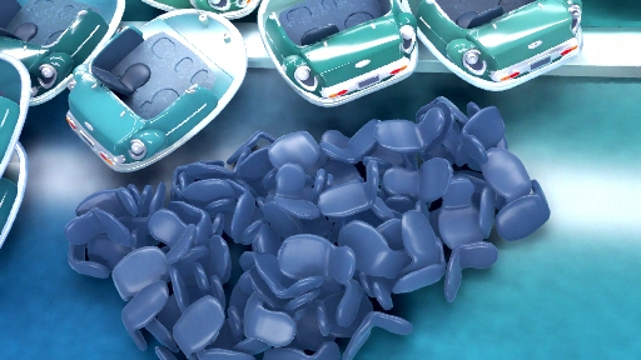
Q: Seen from the camera, which is farther off, the blue seat at (503, 176) or the green shell at (159, 85)?
A) the blue seat B) the green shell
A: B
Q: From the image, estimate how long the green shell at (159, 85) really is.
A) 0.12 meters B) 0.19 meters C) 0.32 meters D) 0.51 meters
A: B
